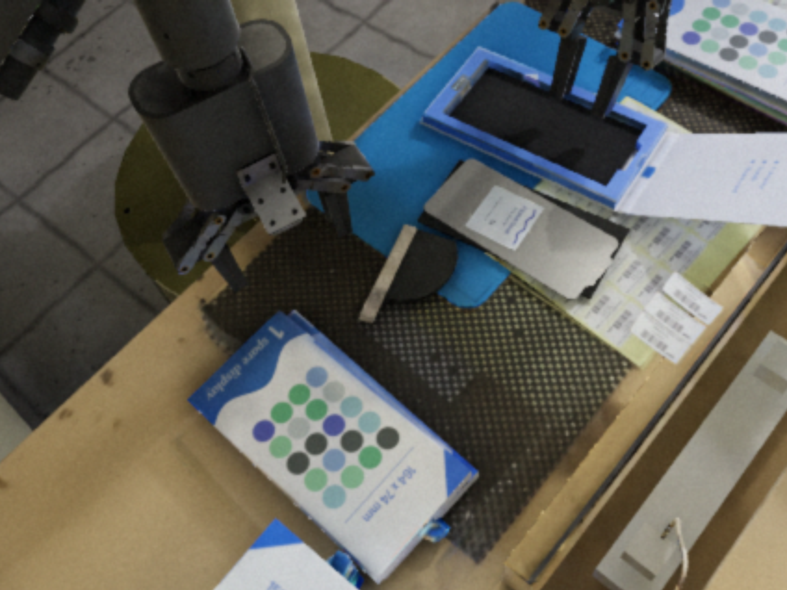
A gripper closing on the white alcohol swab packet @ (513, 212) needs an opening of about 50 millimeters.
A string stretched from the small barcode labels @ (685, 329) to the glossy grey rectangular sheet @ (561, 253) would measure 138 millimeters.
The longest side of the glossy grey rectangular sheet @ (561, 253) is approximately 167 millimeters.
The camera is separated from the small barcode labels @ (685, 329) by 605 millimeters.
